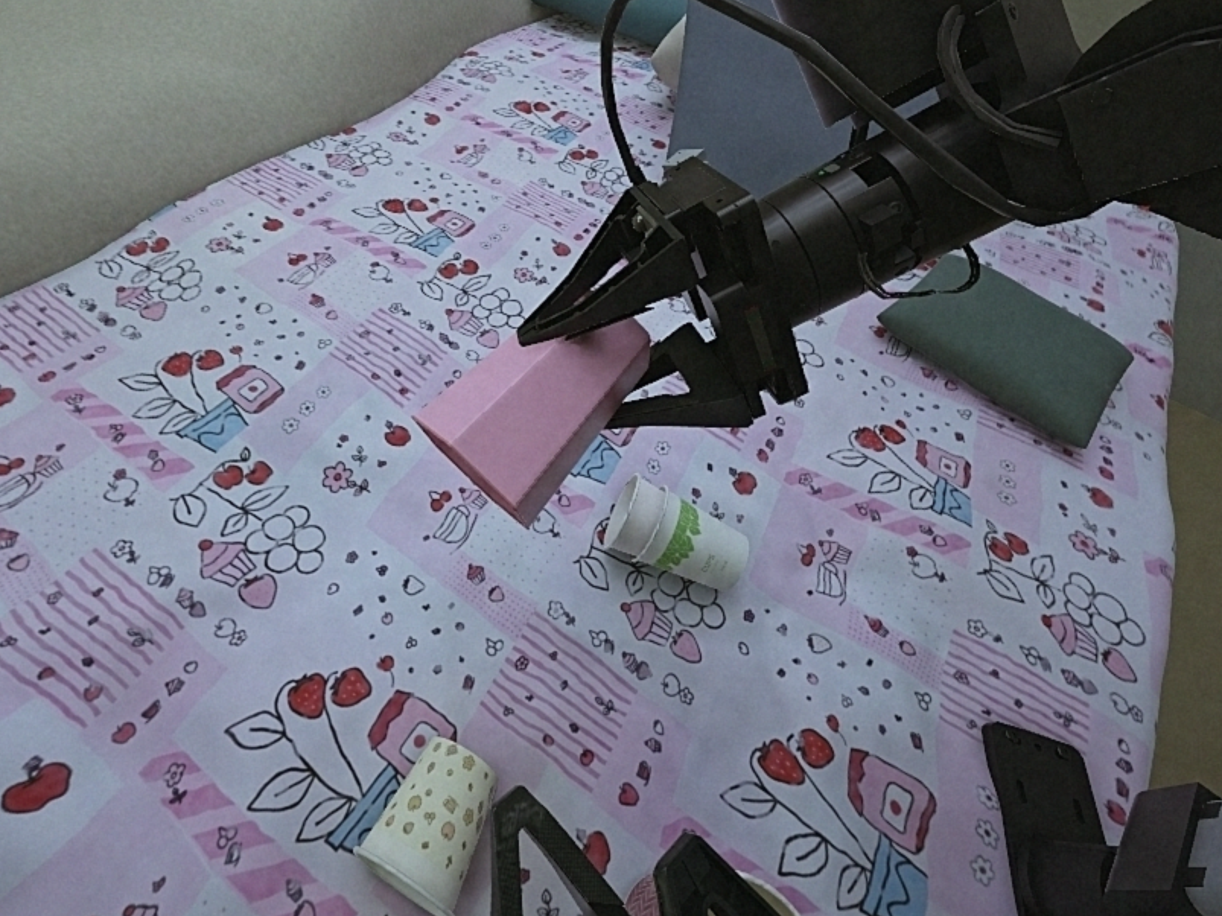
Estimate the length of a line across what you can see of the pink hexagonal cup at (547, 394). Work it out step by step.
Physical span ≈ 6.0 cm
Endpoints: (498, 346), (594, 439)
Span in the image = √((594 − 498)² + (439 − 346)²) = 134 px
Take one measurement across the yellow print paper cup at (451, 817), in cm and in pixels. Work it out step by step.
Physical span ≈ 9.3 cm
Endpoints: (399, 891), (488, 766)
Span in the image = √((488 − 399)² + (891 − 766)²) = 153 px
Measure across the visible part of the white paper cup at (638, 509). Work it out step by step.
Physical span ≈ 6.3 cm
Endpoints: (618, 550), (651, 485)
Span in the image = √((651 − 618)² + (550 − 485)²) = 73 px
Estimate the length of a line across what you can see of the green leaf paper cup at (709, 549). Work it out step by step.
Physical span ≈ 8.4 cm
Endpoints: (656, 526), (745, 565)
Span in the image = √((745 − 656)² + (565 − 526)²) = 97 px
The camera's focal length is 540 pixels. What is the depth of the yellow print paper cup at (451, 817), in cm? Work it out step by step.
Distance from the camera = focal length × physical span ÷ span in the image = 540 × 9.3 ÷ 153 = 32.8 cm
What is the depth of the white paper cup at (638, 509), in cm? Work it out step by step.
Distance from the camera = focal length × physical span ÷ span in the image = 540 × 6.3 ÷ 73 = 46.6 cm
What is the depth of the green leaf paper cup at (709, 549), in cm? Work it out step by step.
Distance from the camera = focal length × physical span ÷ span in the image = 540 × 8.4 ÷ 97 = 46.8 cm
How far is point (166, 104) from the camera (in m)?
0.697
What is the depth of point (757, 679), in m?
0.449
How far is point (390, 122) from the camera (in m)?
0.868
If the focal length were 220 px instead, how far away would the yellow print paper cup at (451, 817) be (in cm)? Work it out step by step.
Distance from the camera = focal length × physical span ÷ span in the image = 220 × 9.3 ÷ 153 = 13.4 cm
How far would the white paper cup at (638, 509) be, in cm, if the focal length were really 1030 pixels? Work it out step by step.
Distance from the camera = focal length × physical span ÷ span in the image = 1030 × 6.3 ÷ 73 = 88.9 cm
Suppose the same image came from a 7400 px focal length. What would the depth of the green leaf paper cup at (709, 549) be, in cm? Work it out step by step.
Distance from the camera = focal length × physical span ÷ span in the image = 7400 × 8.4 ÷ 97 = 640.8 cm
